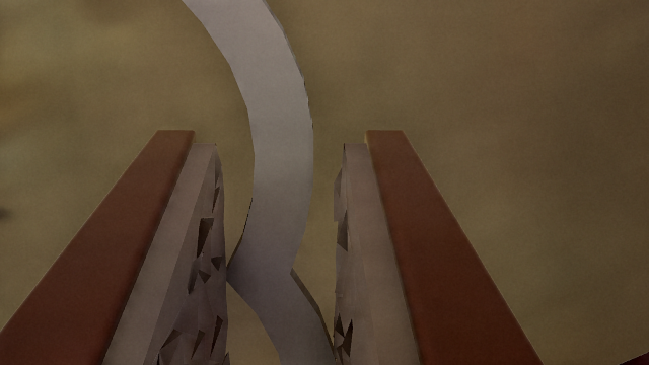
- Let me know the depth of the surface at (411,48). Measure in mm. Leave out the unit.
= 119
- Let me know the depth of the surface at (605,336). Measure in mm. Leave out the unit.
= 138
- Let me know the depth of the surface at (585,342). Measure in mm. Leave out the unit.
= 138
